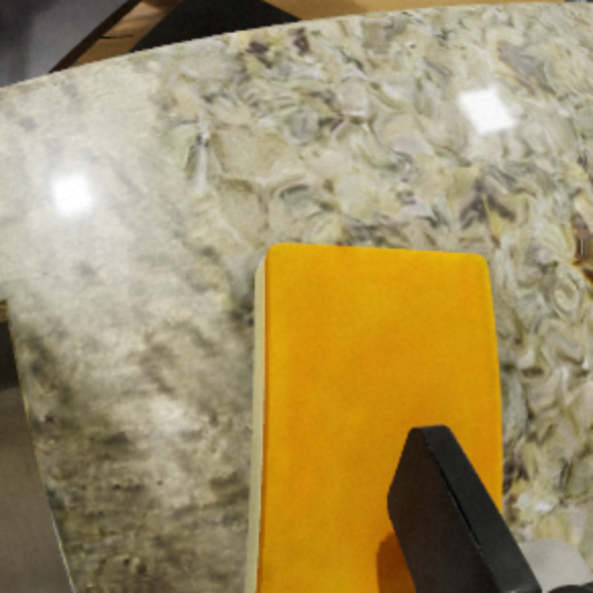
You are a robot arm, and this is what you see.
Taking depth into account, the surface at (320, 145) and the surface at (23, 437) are 23.3 centimetres apart.
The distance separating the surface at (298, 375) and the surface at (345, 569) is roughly 5.2 centimetres.
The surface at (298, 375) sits 13.3 centimetres from the camera.
